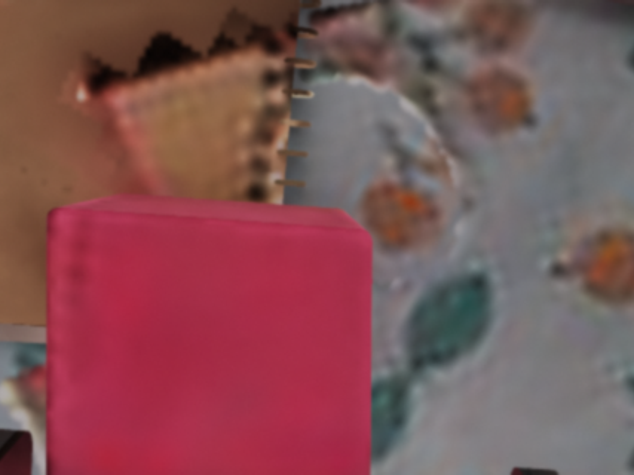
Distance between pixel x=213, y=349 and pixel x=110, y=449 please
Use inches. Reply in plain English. Looks like 1.2in.
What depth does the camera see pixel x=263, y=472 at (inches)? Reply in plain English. Roughly 6.8in.
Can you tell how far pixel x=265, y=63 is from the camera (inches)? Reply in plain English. Around 9.1in.
